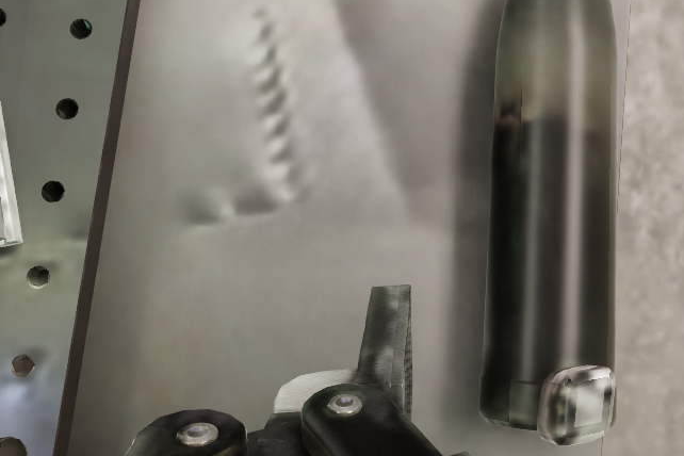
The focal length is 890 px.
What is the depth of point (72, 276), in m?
0.261
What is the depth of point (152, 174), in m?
0.285
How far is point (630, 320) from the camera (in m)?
1.273
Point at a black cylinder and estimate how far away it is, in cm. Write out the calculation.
Position in the image: (557, 22)
Edge pixels: (490, 192), (616, 193)
Size in pixels = √((616 - 490)² + (193 - 192)²) = 126 px
Actual size ≈ 3.8 cm
Distance from the camera = focal length · actual size / size in pixels = 890 · 3.8 / 126 = 26.8 cm
